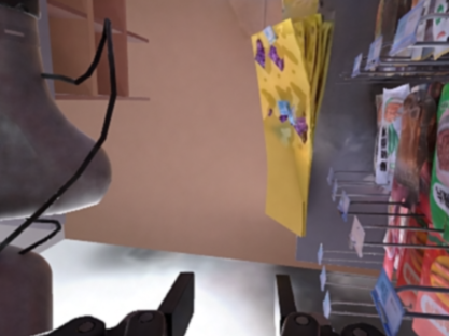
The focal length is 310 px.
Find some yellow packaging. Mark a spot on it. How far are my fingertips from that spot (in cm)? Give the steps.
Where the fingertips would meet: pixel (234, 291), depth ≈ 15.3 cm
Yellow packaging: pixel (282, 158), depth ≈ 117.0 cm
Forward = object depth - fingertip depth = 117.0 - 15.3 = 101.7 cm
Right of the fingertips ≈ 10.1 cm
Down from the fingertips ≈ -9.7 cm
Distance = √(forward² + right² + down²) = √(101.7² + 10.1² + (-9.7)²) = 102.7 cm
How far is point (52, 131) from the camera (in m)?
0.37
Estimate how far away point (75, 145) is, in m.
0.39
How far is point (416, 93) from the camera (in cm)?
64.0
